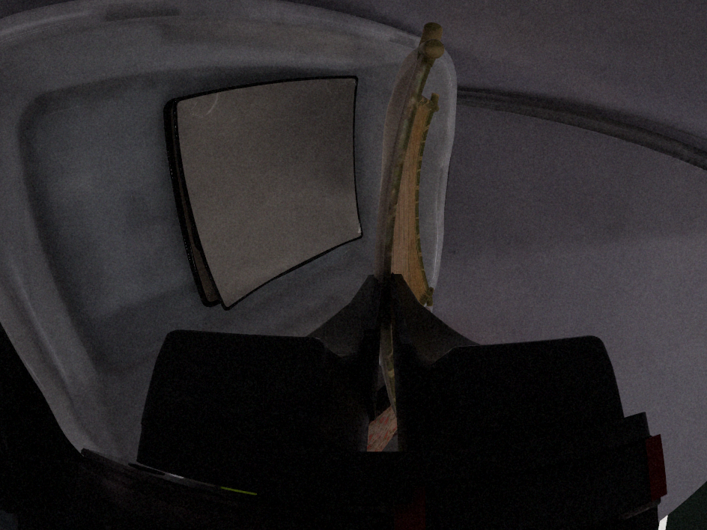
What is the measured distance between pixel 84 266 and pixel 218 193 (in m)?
0.149

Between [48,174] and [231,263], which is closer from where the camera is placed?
[48,174]

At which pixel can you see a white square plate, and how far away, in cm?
(240, 174), 31.0 cm

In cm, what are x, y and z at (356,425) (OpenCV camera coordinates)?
(0.1, 3.8, 7.2)

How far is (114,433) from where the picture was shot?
0.198m

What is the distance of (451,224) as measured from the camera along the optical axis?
718mm

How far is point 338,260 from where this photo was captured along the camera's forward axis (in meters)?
0.491

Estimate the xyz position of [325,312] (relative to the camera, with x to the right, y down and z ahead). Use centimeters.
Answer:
(-3.4, 5.7, 39.6)

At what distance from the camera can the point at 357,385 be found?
2.84 inches

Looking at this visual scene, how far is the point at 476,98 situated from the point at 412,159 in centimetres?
39.2

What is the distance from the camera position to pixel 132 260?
26.9 cm

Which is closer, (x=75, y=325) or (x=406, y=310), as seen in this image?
(x=406, y=310)

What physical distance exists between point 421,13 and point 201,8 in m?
0.155

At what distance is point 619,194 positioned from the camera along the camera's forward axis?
446 mm

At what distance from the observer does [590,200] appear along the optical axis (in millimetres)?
490

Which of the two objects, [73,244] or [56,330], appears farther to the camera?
[73,244]

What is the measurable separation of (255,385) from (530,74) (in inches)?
17.99

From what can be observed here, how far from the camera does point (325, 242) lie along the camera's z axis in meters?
0.422
